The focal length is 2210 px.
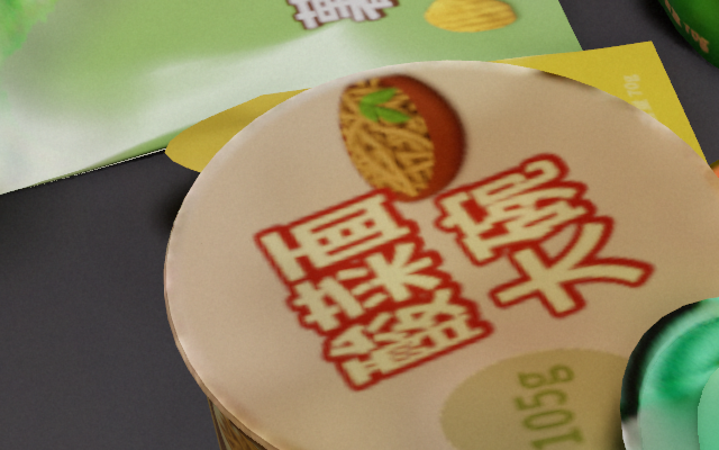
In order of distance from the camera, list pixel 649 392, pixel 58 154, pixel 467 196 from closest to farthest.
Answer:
pixel 649 392 < pixel 467 196 < pixel 58 154

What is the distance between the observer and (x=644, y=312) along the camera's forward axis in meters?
0.527

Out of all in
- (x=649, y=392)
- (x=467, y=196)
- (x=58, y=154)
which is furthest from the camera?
(x=58, y=154)

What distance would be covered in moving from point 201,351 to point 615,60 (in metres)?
0.371

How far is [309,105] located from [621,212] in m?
0.087

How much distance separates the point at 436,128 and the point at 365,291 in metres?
0.059

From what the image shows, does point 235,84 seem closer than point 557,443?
No

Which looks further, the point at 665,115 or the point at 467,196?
the point at 665,115

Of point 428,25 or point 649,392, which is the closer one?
point 649,392

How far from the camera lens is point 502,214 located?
0.549 m

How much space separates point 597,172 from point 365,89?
0.215 feet

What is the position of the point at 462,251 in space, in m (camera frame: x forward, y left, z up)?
(0.540, -0.025, -0.006)

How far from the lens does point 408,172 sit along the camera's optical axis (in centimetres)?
55.8

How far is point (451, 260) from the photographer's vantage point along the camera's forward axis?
0.538 meters

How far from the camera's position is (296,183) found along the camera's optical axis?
0.555 m

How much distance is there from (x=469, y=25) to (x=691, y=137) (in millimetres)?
100

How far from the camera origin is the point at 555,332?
0.523 metres

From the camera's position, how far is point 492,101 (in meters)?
0.576

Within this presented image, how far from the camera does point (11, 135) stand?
32.39 inches

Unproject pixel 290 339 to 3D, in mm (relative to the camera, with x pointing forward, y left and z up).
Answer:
(520, 16, -27)

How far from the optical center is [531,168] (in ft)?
1.837

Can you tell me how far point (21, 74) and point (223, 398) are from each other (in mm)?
355

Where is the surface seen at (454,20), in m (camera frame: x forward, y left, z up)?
(0.864, -0.037, 0.080)
